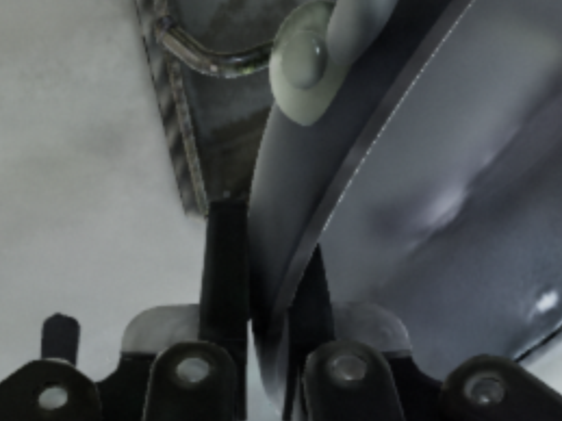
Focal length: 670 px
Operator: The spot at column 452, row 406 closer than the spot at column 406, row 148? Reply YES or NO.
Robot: YES
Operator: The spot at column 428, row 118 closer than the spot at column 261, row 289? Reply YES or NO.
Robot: NO
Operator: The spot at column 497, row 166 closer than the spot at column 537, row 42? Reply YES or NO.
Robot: NO
